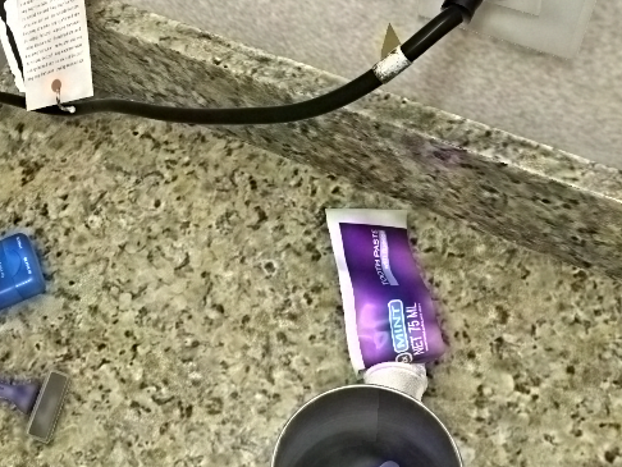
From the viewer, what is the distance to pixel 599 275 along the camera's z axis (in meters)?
0.51

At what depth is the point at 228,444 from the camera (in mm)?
474

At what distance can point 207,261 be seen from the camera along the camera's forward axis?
52.6cm

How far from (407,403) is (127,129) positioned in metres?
0.29

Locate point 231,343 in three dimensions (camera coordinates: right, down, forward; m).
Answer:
(-0.047, 0.065, 0.501)

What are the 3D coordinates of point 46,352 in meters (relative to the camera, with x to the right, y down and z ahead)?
(-0.160, 0.072, 0.504)

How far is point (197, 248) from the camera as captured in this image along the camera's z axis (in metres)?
0.53

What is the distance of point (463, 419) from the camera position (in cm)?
47.5

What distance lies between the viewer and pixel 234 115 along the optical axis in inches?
14.34

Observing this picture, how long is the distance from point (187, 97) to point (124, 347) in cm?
16.3

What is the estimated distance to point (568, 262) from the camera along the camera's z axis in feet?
1.68

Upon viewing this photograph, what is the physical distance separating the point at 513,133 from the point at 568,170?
3.4cm

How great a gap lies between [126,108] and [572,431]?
28.6cm

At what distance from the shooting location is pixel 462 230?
526mm

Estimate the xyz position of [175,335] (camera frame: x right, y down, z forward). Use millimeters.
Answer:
(-80, 61, 505)

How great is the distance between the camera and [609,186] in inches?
17.57
